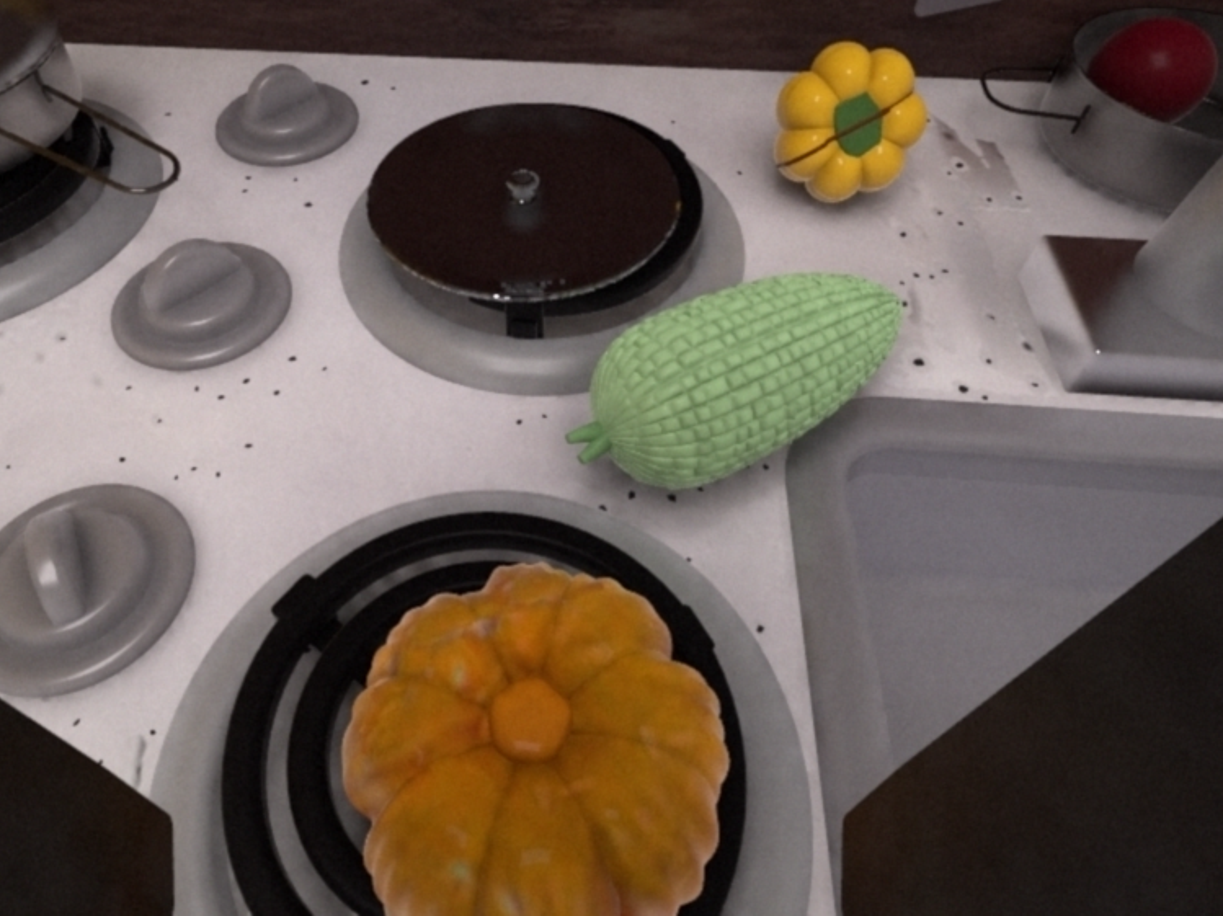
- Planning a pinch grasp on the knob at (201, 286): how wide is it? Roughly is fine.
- 2 in or so.
